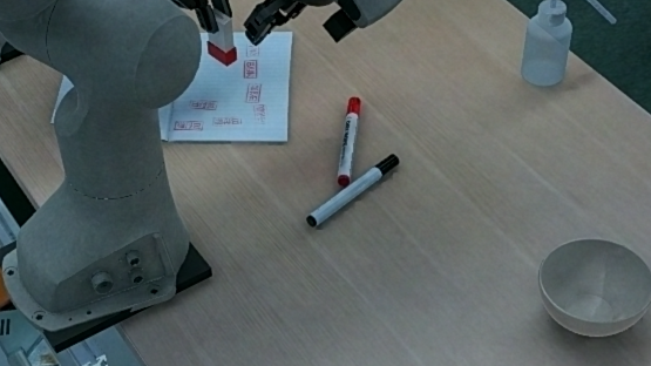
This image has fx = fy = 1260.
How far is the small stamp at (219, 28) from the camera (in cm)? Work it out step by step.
Actual size: about 7.2 cm
Endpoints: (217, 9), (223, 64)
Size in pixels = sqrt((223 - 217)^2 + (64 - 9)^2) = 55 px
Depth = focal length * actual size / size in pixels = 1260 * 7.2 / 55 = 164.9 cm
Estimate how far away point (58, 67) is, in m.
1.23
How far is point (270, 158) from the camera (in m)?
1.58
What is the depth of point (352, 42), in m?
1.70
